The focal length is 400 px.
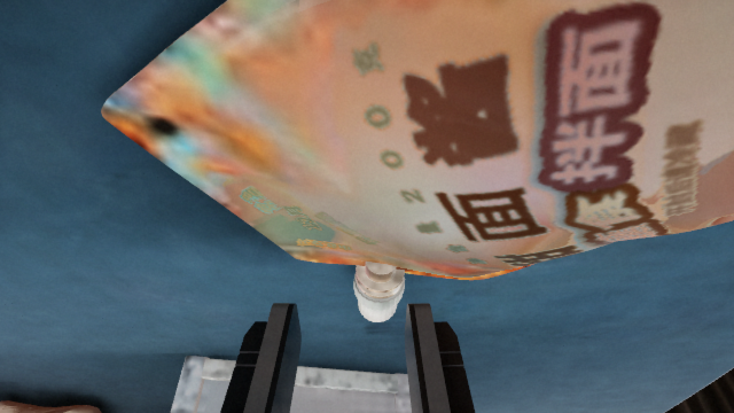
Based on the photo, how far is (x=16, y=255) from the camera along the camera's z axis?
147mm

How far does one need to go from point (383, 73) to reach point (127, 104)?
57 mm

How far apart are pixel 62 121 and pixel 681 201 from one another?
0.134 metres

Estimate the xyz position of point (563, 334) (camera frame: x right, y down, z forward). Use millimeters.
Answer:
(99, 64, 202)

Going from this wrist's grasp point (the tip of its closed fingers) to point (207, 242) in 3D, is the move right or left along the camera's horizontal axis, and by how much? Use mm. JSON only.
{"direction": "left", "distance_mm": 51}

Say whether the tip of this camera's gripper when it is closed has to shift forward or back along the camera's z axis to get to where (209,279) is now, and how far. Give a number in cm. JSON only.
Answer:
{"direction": "forward", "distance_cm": 3.4}

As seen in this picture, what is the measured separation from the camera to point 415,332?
4.48 inches

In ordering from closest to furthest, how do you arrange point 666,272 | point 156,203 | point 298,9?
1. point 298,9
2. point 156,203
3. point 666,272

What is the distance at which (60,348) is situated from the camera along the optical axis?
0.721 ft

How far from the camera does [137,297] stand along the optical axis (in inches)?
6.80

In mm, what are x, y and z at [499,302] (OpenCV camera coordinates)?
(58, 42, 175)

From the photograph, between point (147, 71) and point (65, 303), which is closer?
point (147, 71)

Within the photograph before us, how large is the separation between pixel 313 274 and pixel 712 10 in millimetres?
135

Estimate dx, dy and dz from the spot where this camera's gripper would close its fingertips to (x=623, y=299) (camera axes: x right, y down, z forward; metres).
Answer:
(0.115, 0.000, 0.047)

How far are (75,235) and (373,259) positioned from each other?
0.103 metres

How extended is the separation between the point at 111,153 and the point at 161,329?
0.124 meters

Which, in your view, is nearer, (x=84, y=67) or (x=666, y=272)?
(x=84, y=67)

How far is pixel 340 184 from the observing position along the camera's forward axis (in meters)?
0.087

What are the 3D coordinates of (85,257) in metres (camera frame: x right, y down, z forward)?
(-0.104, 0.019, 0.148)

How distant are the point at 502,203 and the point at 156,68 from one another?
0.232 ft

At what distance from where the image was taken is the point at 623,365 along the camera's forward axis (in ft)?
0.780

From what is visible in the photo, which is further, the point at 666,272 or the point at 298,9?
the point at 666,272

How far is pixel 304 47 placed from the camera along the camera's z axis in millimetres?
66

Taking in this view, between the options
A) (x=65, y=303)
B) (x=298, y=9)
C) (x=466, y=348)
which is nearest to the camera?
(x=298, y=9)

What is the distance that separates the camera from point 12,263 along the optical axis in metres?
0.151

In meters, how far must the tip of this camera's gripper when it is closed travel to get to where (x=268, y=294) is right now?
0.058

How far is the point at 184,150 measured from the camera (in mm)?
94
